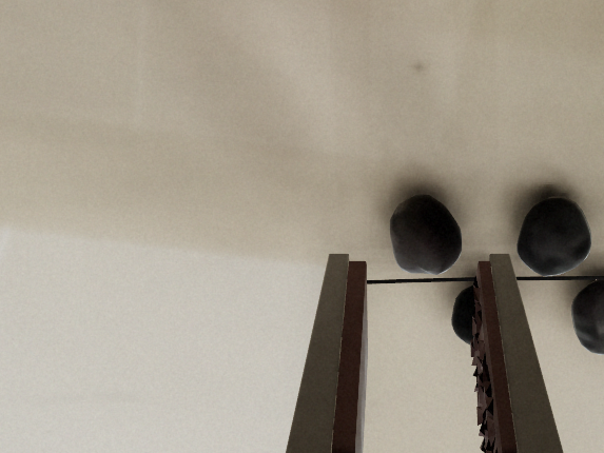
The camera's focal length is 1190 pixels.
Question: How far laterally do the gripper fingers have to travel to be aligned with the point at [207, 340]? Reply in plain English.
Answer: Close to 42 mm left.

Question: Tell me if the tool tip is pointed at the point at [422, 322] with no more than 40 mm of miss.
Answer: yes

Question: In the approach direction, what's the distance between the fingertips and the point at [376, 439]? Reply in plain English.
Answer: Roughly 37 mm ahead of the tips.

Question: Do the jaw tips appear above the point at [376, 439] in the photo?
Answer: Yes.

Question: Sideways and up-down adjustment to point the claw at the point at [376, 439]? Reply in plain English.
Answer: 9 mm left and 55 mm down, roughly.

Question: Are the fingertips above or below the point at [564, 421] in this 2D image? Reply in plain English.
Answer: In the 2D image, the fingertips are above the point at [564, 421].

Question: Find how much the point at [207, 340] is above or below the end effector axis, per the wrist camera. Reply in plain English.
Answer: Target offset 23 mm down.

